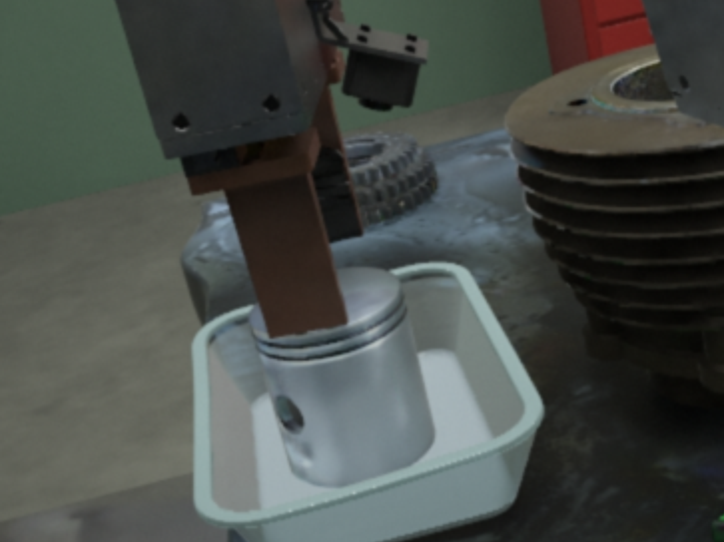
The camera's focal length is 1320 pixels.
Looking through the camera, the metal gear located at x=389, y=152 is about 74.6 cm away.
Looking through the camera, the point at x=194, y=26 is about 36.8 cm away.
Looking through the camera, the point at x=379, y=266 is about 66.9 cm away.
Looking through the camera, the point at x=114, y=469 is about 206.6 cm away.
